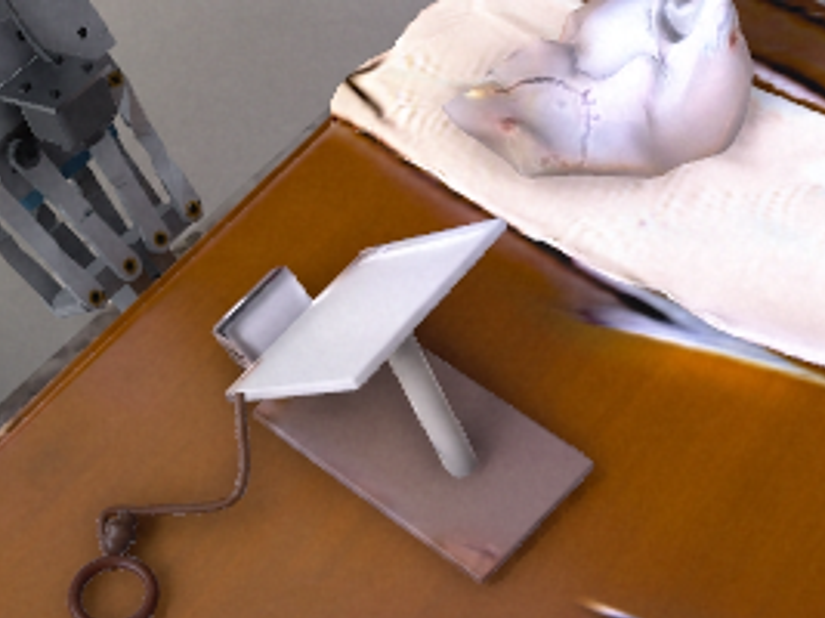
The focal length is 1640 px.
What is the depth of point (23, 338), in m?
1.797
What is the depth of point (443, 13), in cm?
62.3
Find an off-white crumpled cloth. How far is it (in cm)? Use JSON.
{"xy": [665, 109], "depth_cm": 56.3}
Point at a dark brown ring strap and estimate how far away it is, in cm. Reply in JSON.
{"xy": [125, 533], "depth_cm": 49.9}
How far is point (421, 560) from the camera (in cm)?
49.8
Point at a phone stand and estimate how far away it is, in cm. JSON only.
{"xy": [431, 452], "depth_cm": 51.5}
